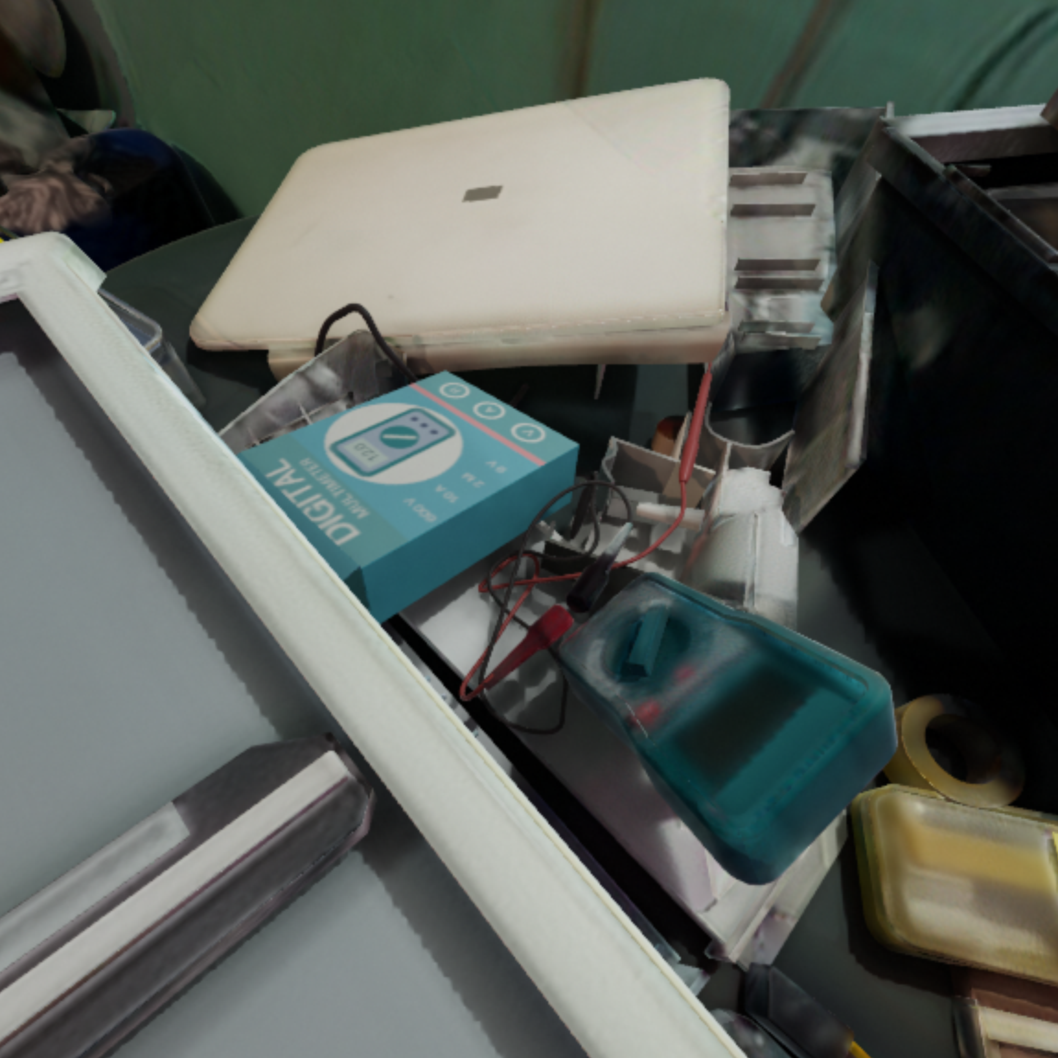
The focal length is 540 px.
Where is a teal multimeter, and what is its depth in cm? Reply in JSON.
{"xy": [814, 727], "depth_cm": 14.5}
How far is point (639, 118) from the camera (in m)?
0.378
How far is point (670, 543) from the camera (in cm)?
31.7
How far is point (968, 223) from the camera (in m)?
0.247
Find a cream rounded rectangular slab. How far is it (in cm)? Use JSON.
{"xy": [521, 280], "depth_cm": 31.7}
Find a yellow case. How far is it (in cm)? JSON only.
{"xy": [1000, 862], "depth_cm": 21.8}
